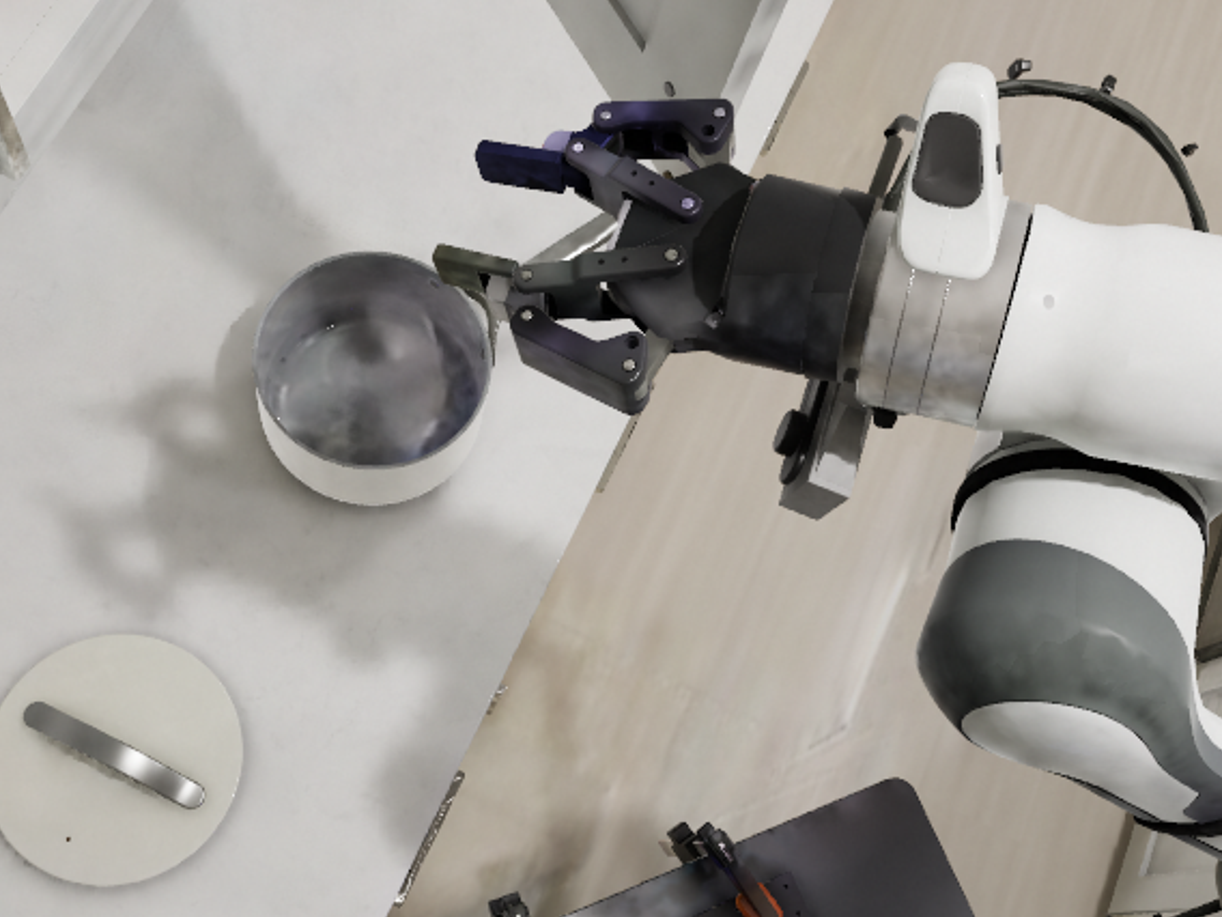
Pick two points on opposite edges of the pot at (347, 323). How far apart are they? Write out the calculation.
Actual size ≈ 21.7 cm
Edges: (340, 499), (396, 254)
Size in pixels = √((396 − 340)² + (499 − 254)²) = 251 px
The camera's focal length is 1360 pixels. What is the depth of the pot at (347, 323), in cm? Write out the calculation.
Depth = focal length × actual size ÷ size in pixels = 1360 × 21.7 ÷ 251 = 117.6 cm
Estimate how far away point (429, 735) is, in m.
1.165
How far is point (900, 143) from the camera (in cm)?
56.2
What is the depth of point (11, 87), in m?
0.702
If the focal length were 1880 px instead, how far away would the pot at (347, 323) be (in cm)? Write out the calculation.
Depth = focal length × actual size ÷ size in pixels = 1880 × 21.7 ÷ 251 = 162.5 cm
